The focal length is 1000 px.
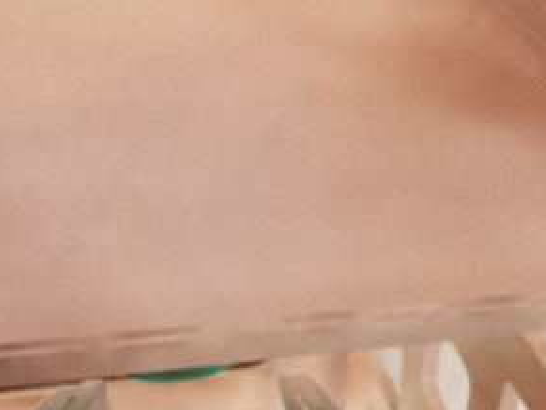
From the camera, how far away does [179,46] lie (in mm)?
86

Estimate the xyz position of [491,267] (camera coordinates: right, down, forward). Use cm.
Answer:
(1.3, 0.4, 5.7)

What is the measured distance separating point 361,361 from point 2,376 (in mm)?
114

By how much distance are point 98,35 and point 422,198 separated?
0.038 m

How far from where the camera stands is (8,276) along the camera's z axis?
56 millimetres

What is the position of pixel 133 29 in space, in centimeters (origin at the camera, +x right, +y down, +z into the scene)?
(-1.3, -1.6, 9.0)

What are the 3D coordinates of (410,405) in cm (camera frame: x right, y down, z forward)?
(1.9, 2.7, 13.4)

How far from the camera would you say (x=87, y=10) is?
94 millimetres

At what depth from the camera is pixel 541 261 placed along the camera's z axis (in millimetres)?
58

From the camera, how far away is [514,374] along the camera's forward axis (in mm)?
97

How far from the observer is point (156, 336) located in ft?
0.171

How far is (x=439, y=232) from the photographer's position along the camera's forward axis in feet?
0.199

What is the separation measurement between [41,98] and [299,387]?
0.232ft

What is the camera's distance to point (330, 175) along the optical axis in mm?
67

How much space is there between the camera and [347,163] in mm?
68

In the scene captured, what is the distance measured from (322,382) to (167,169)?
11.1cm
